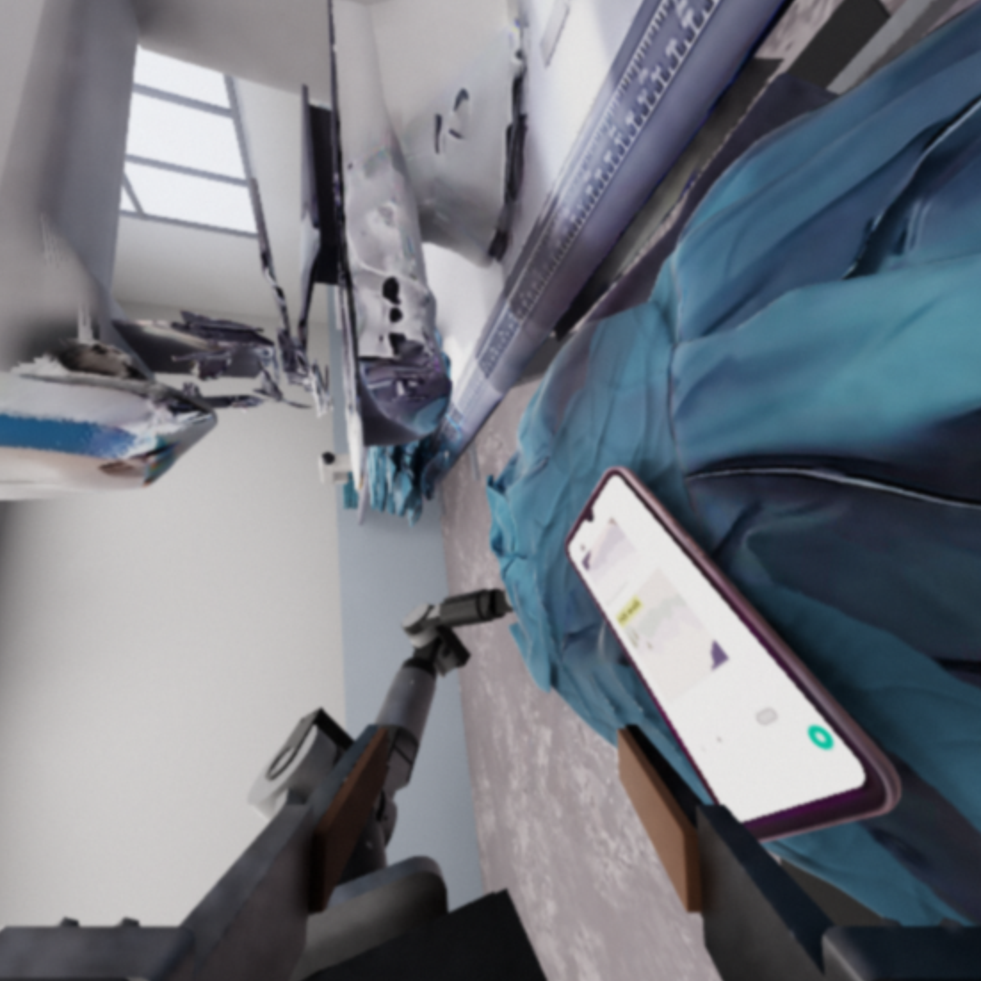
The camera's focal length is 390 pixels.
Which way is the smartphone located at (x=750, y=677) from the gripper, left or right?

right

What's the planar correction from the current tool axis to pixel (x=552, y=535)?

0.042 meters to the right, 0.071 meters up

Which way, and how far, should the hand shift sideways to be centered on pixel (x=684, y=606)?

0.084 meters to the right

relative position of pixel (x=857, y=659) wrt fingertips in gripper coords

0.130 meters to the right, 0.024 meters up, 0.015 meters forward

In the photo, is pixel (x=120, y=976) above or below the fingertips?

below

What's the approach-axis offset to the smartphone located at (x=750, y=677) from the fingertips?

0.027 meters

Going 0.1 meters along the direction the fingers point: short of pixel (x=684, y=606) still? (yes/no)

no

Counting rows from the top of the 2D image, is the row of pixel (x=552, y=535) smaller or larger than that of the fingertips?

smaller

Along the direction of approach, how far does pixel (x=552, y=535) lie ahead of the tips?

0.180 meters

